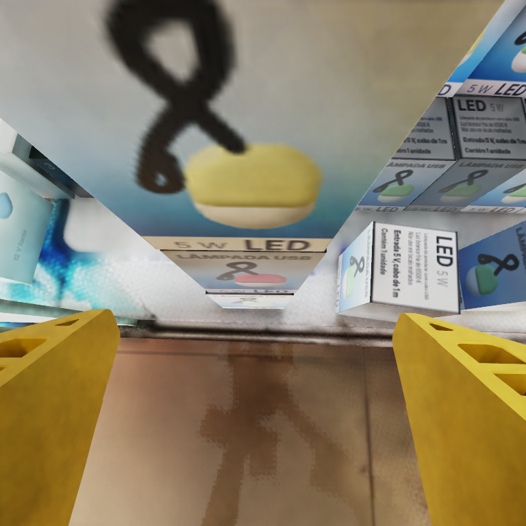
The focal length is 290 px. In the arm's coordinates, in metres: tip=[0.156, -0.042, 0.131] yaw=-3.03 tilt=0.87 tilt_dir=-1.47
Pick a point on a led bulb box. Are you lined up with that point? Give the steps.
Led bulb box: at (479, 159)
Going straight down, the gripper lands at: (259, 331)
Gap right in the picture ≈ 0.167 m
Gap up in the picture ≈ 0.130 m
Picture right, in the arm's axes = (cos(yaw), sin(yaw)) = (cos(-3.03), sin(-3.03)) = (-0.994, -0.111)
Picture up, in the arm's axes = (-sin(yaw), cos(yaw)) = (0.111, -0.994)
Move = gap right × picture right + gap up × picture up = 0.167 × (-0.994, -0.111) + 0.130 × (0.111, -0.994) = (-0.152, -0.148) m
Goal = tip + move = (0.156, -0.042) + (-0.152, -0.148) = (0.004, -0.190) m
Length of the move = √((-0.152)² + (-0.148)²) = 0.212 m
Lined up (within 0.02 m)? 0.212 ≥ 0.02, so no
